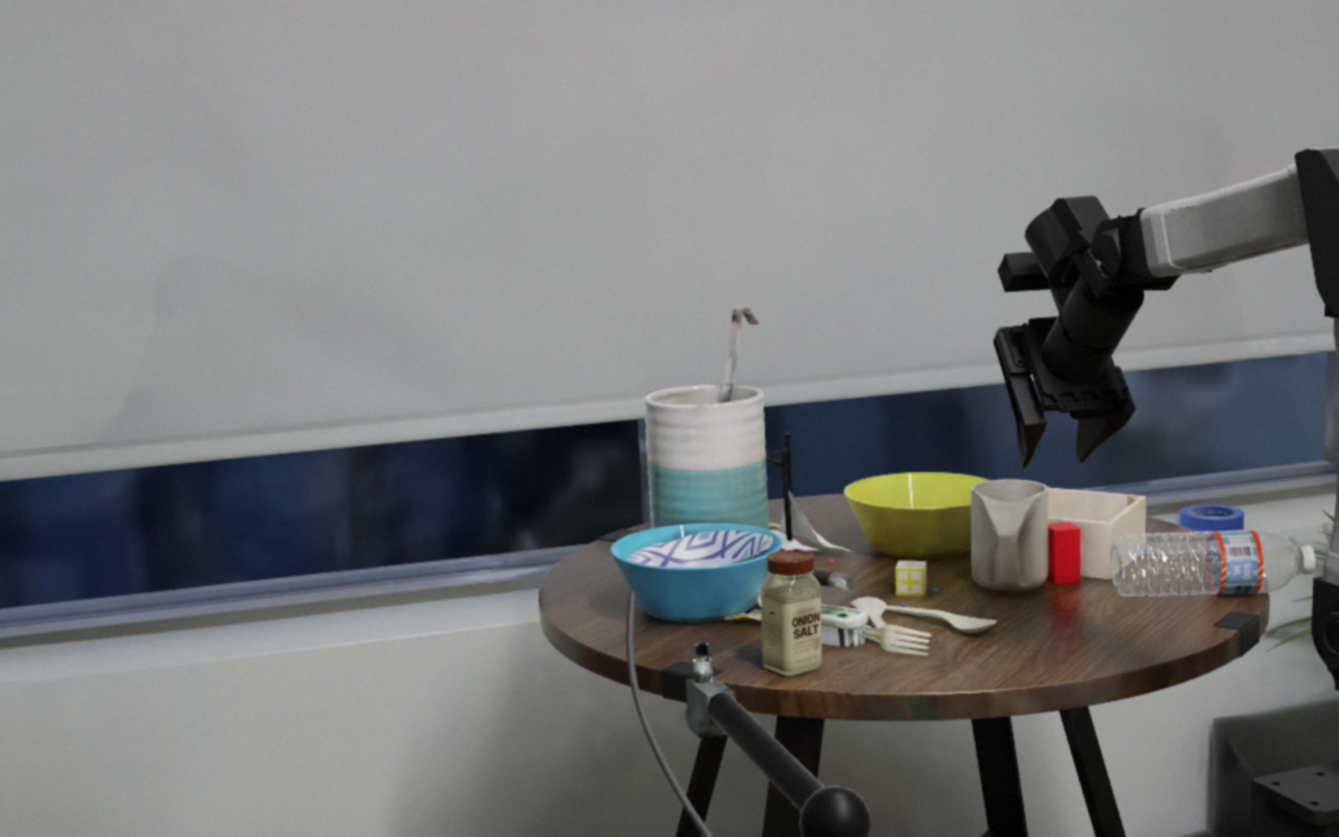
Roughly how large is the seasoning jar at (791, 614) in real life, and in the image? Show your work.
True size ≈ 9.2 cm
Edges: (791, 575), (791, 676)
Size in pixels = 676 - 575 = 101 px
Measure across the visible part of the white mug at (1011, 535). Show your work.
True size ≈ 7.7 cm
Edges: (971, 535), (1047, 535)
Size in pixels = 1047 - 971 = 76 px
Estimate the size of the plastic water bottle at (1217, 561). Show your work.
True size ≈ 18.8 cm
Edges: (1110, 565), (1303, 559)
Size in pixels = √((1303 - 1110)² + (565 - 559)²) = 193 px
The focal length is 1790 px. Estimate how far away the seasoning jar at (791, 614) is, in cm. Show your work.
Distance from the camera = focal length · true size / size in pixels = 1790 · 9.2 / 101 = 163.0 cm
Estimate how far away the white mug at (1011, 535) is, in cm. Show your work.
Distance from the camera = focal length · true size / size in pixels = 1790 · 7.7 / 76 = 181.4 cm
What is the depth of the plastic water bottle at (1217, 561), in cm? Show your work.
Distance from the camera = focal length · true size / size in pixels = 1790 · 18.8 / 193 = 174.4 cm
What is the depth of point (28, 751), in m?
2.345
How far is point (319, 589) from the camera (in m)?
2.624
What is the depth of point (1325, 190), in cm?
124.4
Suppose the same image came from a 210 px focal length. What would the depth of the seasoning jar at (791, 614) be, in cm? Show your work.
Distance from the camera = focal length · true size / size in pixels = 210 · 9.2 / 101 = 19.1 cm
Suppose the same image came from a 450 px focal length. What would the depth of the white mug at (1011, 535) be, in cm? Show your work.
Distance from the camera = focal length · true size / size in pixels = 450 · 7.7 / 76 = 45.6 cm
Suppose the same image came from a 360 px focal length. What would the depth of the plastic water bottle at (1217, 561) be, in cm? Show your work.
Distance from the camera = focal length · true size / size in pixels = 360 · 18.8 / 193 = 35.1 cm
